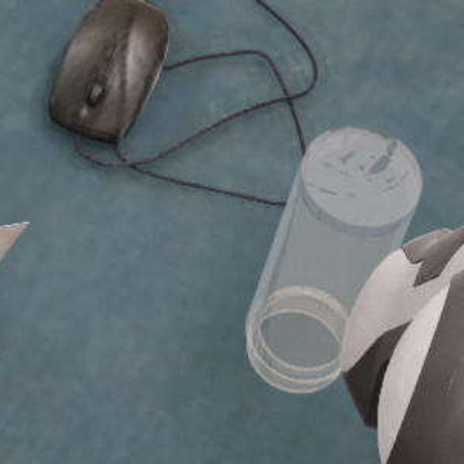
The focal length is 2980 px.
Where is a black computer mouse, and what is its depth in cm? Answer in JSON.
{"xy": [113, 62], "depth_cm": 182.9}
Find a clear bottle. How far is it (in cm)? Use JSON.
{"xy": [290, 312], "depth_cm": 168.4}
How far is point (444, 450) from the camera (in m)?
0.97
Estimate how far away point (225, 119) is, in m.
1.84
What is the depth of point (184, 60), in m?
1.87
